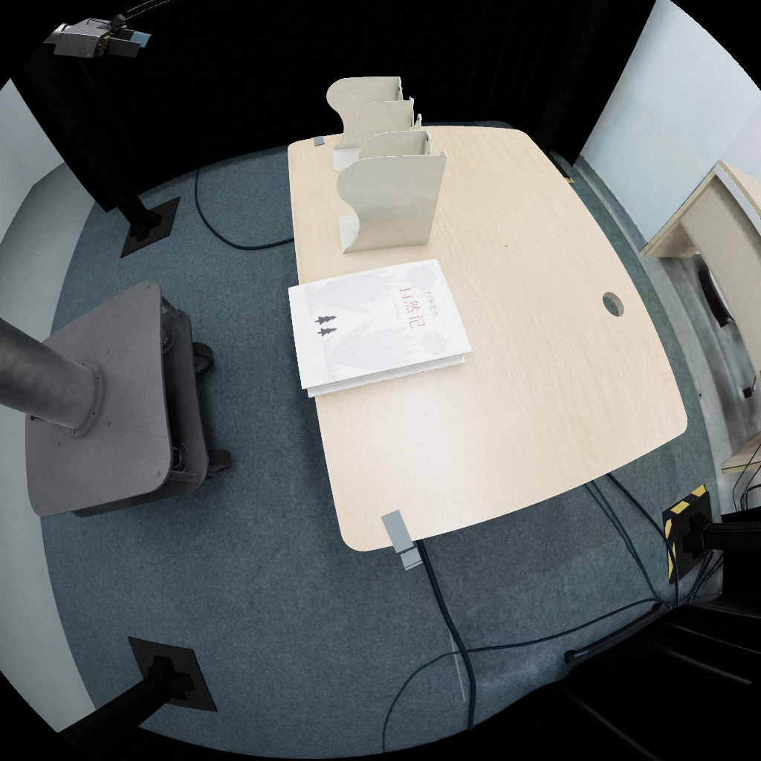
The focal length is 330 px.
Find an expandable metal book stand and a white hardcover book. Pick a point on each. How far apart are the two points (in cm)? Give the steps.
Expandable metal book stand: pixel (383, 195), depth: about 38.2 cm
White hardcover book: pixel (357, 311), depth: about 40.7 cm
Offset in the image plane: about 15.8 cm
Depth offset = 40.7 - 38.2 = 2.5 cm
Straight-line distance = sqrt(offset in the image plane^2 + depth offset^2) = sqrt(15.8^2 + 2.5^2) = 16.0 cm
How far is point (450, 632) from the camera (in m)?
0.772
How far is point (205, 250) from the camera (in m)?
1.225
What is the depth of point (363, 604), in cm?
82.5
